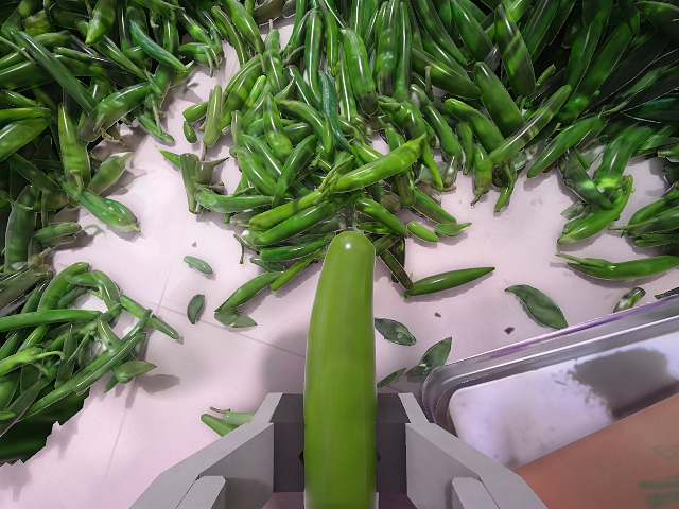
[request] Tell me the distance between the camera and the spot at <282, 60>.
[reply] Somewhere near 35.4 centimetres.
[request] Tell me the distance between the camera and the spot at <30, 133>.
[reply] Somewhere near 33.1 centimetres.
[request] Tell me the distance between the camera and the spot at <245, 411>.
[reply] Somewhere near 33.4 centimetres.
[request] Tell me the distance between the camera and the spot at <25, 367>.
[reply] Somewhere near 30.6 centimetres.
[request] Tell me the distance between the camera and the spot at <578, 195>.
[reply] Somewhere near 30.4 centimetres.
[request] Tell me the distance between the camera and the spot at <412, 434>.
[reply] Somewhere near 5.8 centimetres.
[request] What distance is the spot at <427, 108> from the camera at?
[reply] Estimated at 32.3 centimetres.
